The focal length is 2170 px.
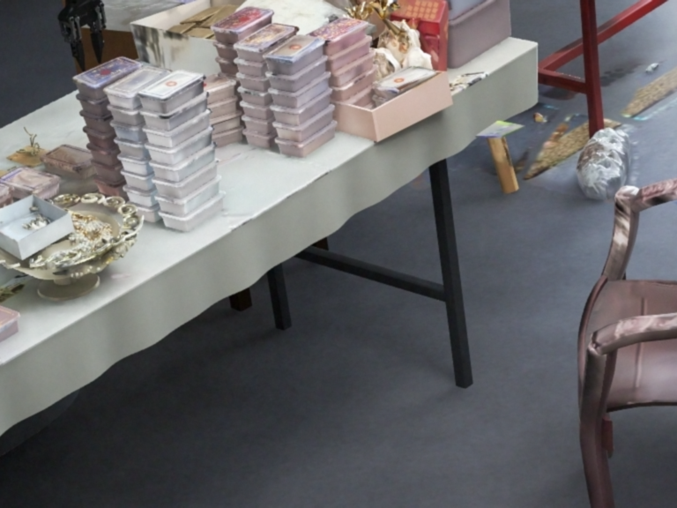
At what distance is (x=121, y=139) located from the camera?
3.711 metres

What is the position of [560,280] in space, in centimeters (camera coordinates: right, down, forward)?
(50.1, 5.9, 489.4)

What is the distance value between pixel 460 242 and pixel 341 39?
4.261ft

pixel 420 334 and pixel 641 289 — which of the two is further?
pixel 420 334

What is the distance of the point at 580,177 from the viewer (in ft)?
17.380

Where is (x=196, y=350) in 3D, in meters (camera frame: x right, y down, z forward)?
(-0.314, 0.213, 4.787)

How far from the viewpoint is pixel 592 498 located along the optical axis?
3.626 metres

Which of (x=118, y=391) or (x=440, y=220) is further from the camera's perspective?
(x=118, y=391)

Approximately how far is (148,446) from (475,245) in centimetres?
106.7

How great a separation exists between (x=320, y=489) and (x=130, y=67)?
0.961 meters

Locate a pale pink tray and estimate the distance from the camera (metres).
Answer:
(421, 106), 4.000 metres

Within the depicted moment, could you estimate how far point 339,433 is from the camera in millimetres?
4385

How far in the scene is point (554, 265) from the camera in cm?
496.7

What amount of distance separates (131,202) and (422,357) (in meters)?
1.056

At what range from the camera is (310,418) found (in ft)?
14.615

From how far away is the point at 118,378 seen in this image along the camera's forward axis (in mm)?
4709

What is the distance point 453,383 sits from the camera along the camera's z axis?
4.519m

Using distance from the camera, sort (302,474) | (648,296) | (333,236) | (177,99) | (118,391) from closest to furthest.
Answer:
(177,99)
(648,296)
(302,474)
(118,391)
(333,236)
